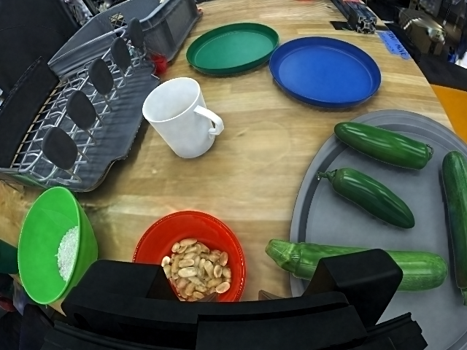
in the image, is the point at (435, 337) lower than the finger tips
yes
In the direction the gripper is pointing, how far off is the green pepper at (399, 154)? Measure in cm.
9.0 cm
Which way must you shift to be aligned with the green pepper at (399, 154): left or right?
right
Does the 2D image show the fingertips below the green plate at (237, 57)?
yes
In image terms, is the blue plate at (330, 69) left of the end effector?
no
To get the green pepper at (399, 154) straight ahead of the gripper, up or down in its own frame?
up
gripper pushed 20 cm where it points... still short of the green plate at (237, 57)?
yes
